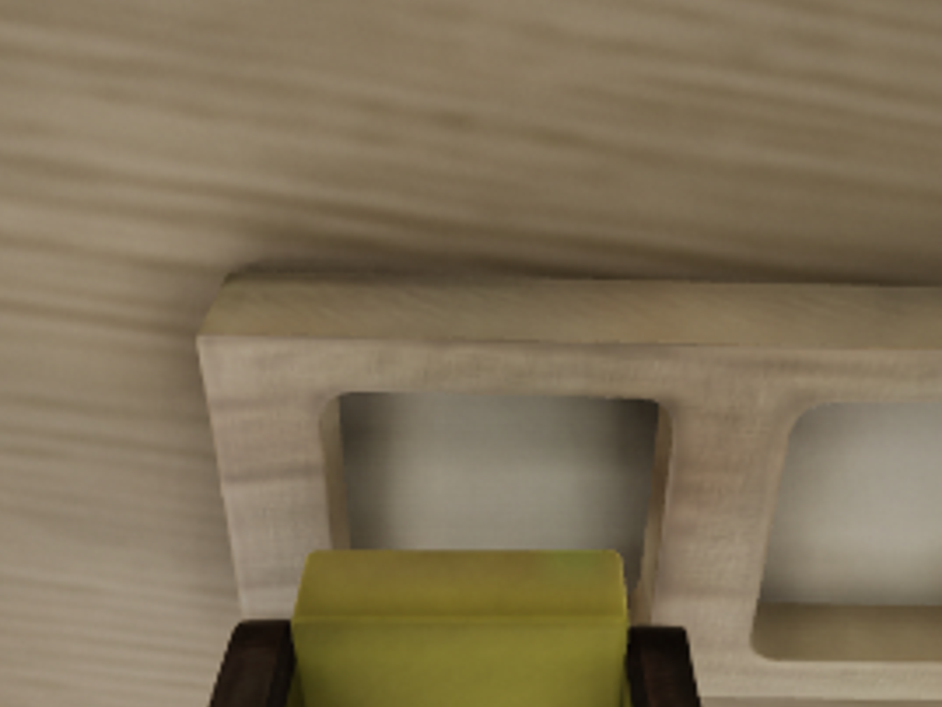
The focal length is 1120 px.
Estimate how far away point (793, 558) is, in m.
0.145
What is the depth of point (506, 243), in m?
0.125
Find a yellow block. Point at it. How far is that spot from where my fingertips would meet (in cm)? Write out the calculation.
Where the fingertips would meet: at (468, 676), depth ≈ 11.9 cm
Yellow block: at (449, 656), depth ≈ 10.6 cm
Forward = object depth - fingertip depth = 10.6 - 11.9 = -1.3 cm
Right of the fingertips ≈ -0.1 cm
Down from the fingertips ≈ -0.5 cm
Straight-line distance = sqrt(forward^2 + right^2 + down^2) = sqrt((-1.3)^2 + (-0.1)^2 + (-0.5)^2) = 1.4 cm
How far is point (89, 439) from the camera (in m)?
0.141
